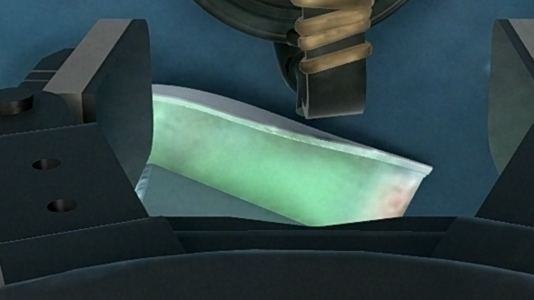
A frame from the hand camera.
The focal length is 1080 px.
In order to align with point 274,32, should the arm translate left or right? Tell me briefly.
Going by the photo, left.
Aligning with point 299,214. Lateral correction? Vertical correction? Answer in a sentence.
The move is 0.9 cm to the left and 10.6 cm down.
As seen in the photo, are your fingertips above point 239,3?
No.
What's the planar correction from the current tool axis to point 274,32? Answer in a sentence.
The in-plane displacement from the gripper axis to point 274,32 amounts to 1.3 cm to the left and 2.4 cm down.
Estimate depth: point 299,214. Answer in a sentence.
The depth is 36.2 cm.
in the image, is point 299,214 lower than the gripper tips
Yes.
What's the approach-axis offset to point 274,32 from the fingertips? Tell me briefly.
11.3 cm along the approach axis.
